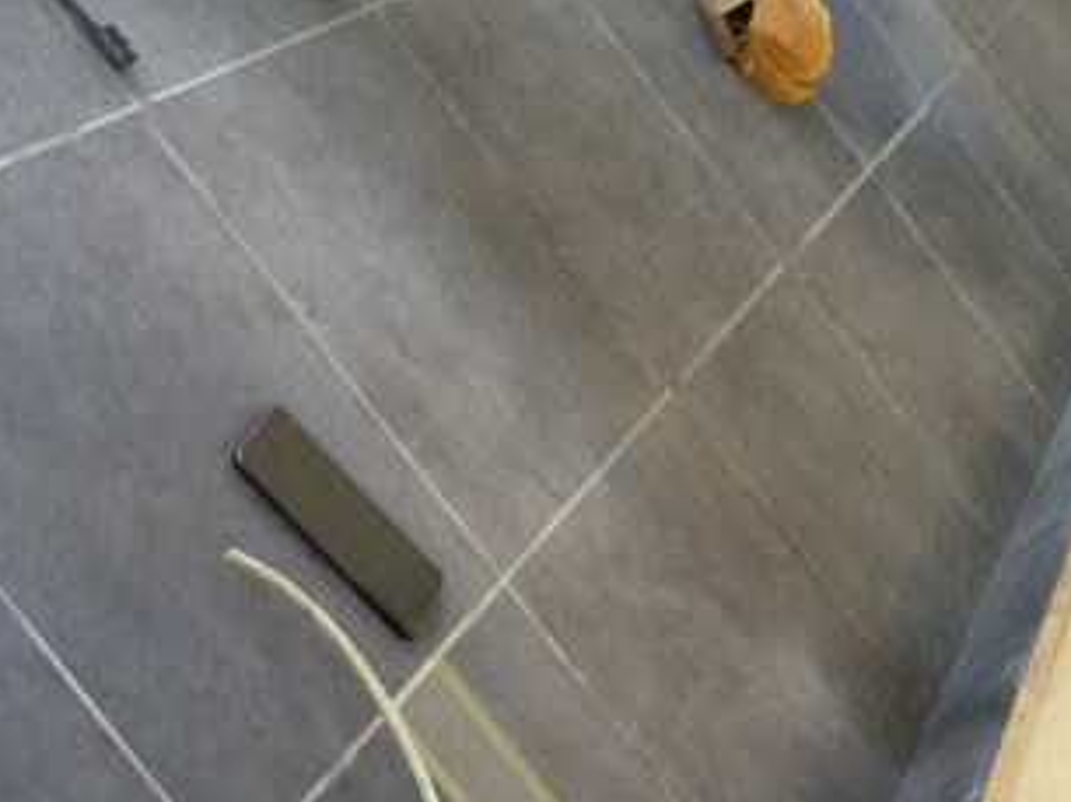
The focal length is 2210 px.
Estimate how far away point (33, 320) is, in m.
1.277
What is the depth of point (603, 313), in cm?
183.5
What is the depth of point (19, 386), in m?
1.237
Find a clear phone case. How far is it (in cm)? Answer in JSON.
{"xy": [481, 761], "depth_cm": 136.8}
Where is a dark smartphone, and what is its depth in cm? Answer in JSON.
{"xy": [267, 450], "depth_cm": 136.4}
